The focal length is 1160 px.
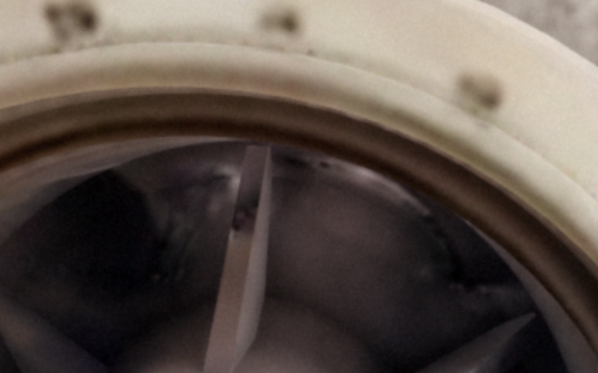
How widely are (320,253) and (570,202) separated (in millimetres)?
74

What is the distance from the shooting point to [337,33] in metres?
0.133

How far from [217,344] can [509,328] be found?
57 mm

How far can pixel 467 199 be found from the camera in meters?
0.142

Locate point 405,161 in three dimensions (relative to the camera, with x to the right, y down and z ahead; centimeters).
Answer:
(1.3, -0.3, 14.2)

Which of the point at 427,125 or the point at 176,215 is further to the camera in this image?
the point at 176,215

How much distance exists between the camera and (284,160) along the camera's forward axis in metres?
0.197

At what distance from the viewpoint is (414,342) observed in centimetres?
19.8

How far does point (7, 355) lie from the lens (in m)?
0.172

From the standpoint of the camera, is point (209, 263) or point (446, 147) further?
point (209, 263)

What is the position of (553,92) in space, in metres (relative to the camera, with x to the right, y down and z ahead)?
(0.029, -0.011, 0.134)

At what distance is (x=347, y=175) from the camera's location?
0.197m

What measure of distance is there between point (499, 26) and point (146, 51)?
40mm

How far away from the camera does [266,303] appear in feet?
0.641

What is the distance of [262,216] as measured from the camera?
0.612ft

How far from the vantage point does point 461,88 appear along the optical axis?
13.3cm

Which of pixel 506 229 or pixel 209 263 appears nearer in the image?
pixel 506 229

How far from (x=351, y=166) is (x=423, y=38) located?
0.063 m

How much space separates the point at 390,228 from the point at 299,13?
7.4 cm

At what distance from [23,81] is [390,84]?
4.1 centimetres

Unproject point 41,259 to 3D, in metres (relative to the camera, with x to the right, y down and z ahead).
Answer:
(-0.044, 0.012, 0.199)
